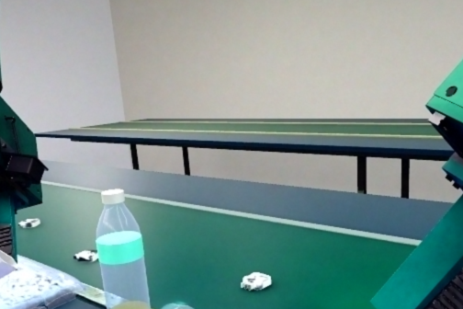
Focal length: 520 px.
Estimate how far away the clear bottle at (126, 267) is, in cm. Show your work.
Real size ≈ 6.0 cm
Opposite edges: (101, 271), (144, 265)
Size in pixels = √((144 − 101)² + (271 − 265)²) = 43 px
Distance from the camera = focal length × real size ÷ size in pixels = 520 × 6.0 ÷ 43 = 72.6 cm
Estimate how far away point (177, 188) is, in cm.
171.4
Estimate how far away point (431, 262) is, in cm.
26.2
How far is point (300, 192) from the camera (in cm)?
153.8
